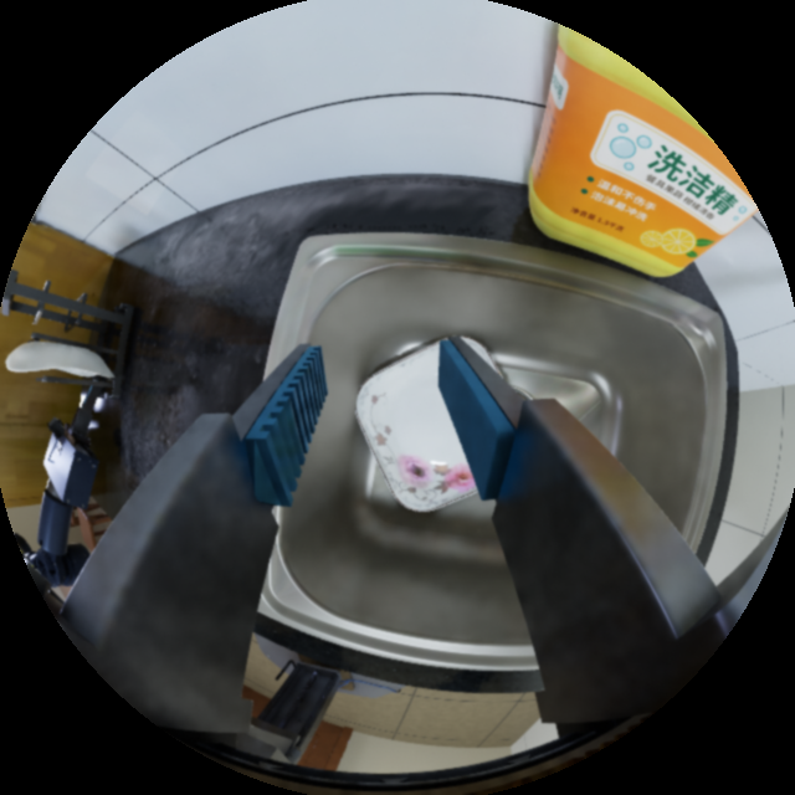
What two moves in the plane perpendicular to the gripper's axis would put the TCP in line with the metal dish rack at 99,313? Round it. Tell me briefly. That's 39 cm left and 3 cm up.
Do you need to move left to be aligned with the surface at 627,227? no
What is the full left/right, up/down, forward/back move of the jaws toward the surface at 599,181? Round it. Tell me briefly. I'd say 12 cm right, 9 cm up and 5 cm forward.
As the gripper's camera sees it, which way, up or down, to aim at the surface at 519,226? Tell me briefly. Up in the wrist-cam view.
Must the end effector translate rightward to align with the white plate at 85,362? no
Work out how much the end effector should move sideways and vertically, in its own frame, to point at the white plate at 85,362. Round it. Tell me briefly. Move 37 cm left and 2 cm down.
